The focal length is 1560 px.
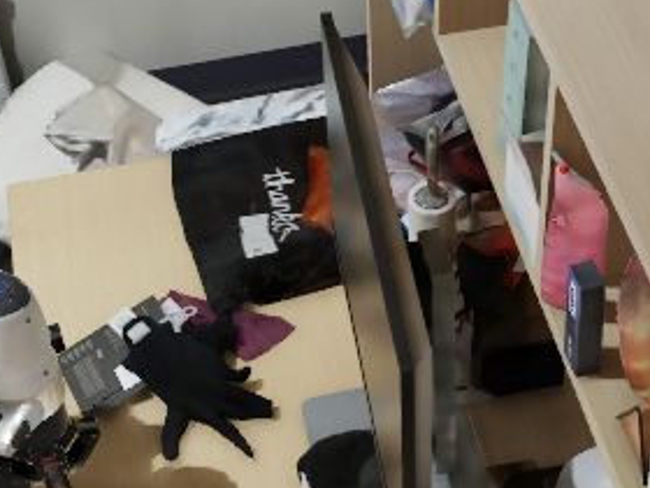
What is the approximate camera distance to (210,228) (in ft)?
7.42

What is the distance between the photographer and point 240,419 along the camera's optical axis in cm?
202.4

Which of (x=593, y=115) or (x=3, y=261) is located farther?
(x=3, y=261)

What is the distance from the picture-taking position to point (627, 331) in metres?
1.35

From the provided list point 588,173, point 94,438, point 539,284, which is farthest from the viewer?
point 94,438

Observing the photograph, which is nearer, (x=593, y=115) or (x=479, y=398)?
(x=593, y=115)

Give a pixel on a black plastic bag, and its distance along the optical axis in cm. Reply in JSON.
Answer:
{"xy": [275, 259], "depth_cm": 217.9}

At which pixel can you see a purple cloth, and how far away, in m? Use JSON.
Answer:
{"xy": [244, 347], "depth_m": 2.106}

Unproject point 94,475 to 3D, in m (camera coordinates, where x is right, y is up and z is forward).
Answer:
(-0.291, -0.291, 1.987)

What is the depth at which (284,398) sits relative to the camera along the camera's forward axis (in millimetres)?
2051

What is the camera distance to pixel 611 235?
4.821 ft

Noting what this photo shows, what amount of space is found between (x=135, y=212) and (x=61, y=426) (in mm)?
566

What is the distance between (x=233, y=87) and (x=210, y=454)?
1768 mm

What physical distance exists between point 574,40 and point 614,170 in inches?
6.41

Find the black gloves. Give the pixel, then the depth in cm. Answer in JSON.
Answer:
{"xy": [168, 366], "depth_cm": 203.4}

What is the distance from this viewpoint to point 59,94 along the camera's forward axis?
9.817 ft

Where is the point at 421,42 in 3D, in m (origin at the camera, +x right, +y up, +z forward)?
(0.142, 0.296, 2.296)

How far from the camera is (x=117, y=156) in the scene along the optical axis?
2887 millimetres

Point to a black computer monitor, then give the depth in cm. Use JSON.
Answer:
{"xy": [414, 352], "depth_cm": 145.5}

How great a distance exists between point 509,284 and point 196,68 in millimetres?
1708

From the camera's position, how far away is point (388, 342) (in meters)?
1.49
